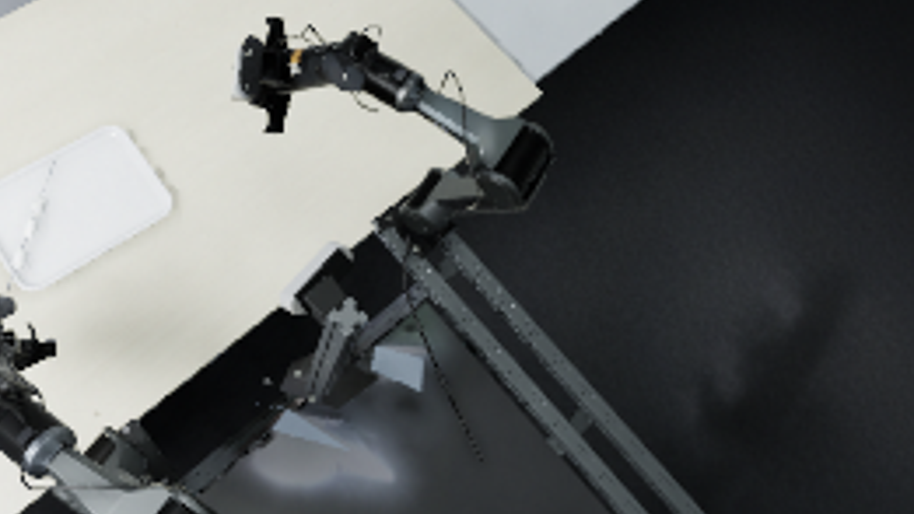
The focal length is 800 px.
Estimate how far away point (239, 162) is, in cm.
138.1
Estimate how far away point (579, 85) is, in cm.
251.4
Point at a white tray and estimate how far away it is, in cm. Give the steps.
Location: (103, 215)
Edge pixels: (43, 157), (100, 255)
Size in pixels = √((100 - 43)² + (255 - 157)²) = 113 px
True size ≈ 19.1 cm
Distance = focal length · true size / size in pixels = 800 · 19.1 / 113 = 135.2 cm
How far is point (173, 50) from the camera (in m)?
1.44
